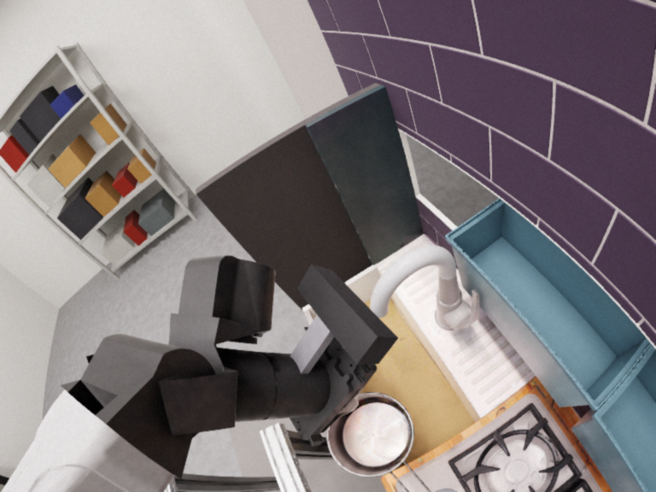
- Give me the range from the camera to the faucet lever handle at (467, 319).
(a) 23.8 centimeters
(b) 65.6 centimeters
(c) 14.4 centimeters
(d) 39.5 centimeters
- d
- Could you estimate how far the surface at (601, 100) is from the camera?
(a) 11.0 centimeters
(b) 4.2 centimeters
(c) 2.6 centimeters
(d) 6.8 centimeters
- a
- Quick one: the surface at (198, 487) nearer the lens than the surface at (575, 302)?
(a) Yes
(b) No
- b
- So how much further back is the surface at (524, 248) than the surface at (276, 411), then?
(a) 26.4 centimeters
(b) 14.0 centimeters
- b
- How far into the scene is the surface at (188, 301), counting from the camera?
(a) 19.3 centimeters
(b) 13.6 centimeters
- a
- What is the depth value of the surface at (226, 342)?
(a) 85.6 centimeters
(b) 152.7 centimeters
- b
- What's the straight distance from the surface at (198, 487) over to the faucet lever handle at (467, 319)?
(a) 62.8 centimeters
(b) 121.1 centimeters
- a
